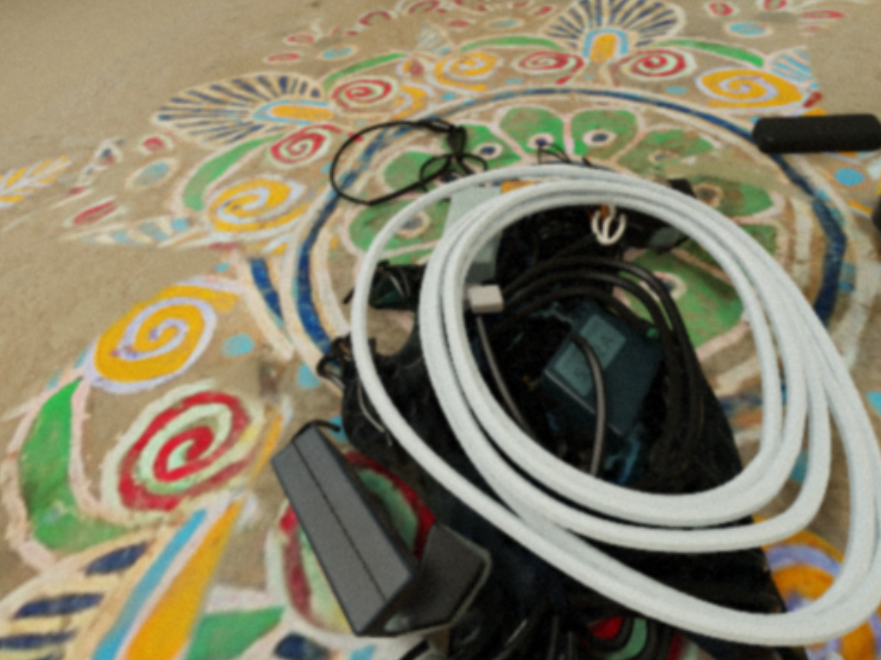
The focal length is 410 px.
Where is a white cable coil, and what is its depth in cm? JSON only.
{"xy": [548, 534], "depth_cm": 13.9}
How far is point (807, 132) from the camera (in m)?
0.358
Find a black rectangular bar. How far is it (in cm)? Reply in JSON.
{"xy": [819, 128], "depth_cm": 36.0}
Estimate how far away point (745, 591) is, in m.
0.138
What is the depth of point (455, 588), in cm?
15.7
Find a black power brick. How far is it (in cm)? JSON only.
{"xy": [335, 514], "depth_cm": 16.7}
